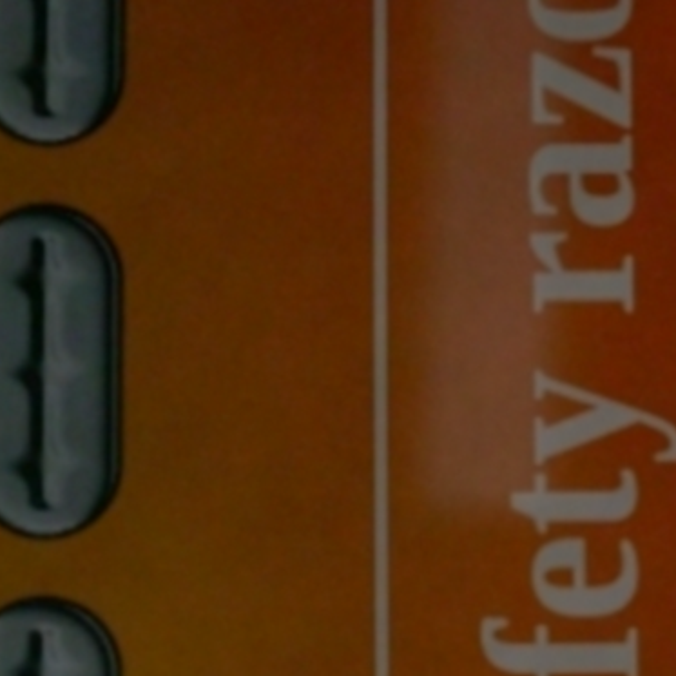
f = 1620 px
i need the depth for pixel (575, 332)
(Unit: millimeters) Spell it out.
One hundred ten millimetres
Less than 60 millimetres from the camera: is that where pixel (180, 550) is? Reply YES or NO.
NO
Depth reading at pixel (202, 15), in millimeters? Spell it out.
One hundred thirteen millimetres
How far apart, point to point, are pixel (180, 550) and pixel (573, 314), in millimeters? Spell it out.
Thirty-one millimetres
